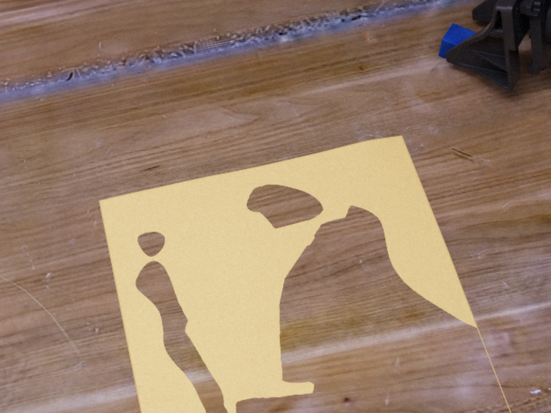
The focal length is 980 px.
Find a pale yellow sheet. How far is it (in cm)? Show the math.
Pixel: (219, 252)
Opposite edges: (129, 350), (458, 277)
Size in the image = sqrt((458 - 129)^2 + (350 - 277)^2) = 337 px
True size ≈ 30.2 cm
Depth = focal length * true size / size in the image = 980 * 30.2 / 337 = 87.8 cm
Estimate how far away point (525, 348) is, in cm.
84.4
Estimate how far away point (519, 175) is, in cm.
92.6
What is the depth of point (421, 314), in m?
0.863
